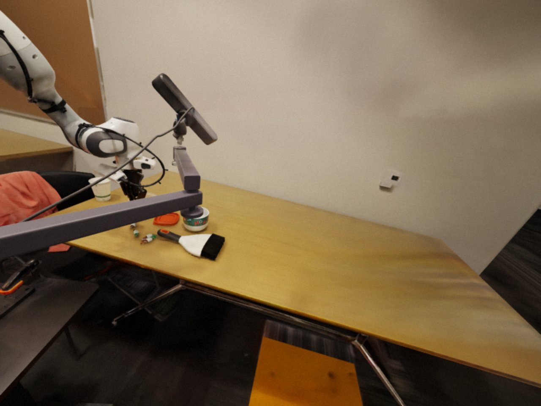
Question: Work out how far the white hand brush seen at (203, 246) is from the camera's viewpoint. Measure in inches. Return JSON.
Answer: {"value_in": 33.1}

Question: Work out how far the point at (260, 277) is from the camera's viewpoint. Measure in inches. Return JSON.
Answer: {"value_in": 31.0}

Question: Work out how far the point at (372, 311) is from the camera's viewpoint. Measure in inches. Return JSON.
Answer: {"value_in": 29.4}

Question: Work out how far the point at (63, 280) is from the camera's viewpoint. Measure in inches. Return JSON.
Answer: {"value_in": 24.1}

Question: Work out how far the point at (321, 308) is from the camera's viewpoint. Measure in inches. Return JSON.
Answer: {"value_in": 28.1}

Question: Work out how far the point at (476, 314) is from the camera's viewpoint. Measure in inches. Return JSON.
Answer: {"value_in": 32.8}

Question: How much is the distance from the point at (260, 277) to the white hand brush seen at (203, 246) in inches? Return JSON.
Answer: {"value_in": 11.1}

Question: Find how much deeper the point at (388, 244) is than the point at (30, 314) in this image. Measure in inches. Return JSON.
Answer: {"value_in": 27.5}

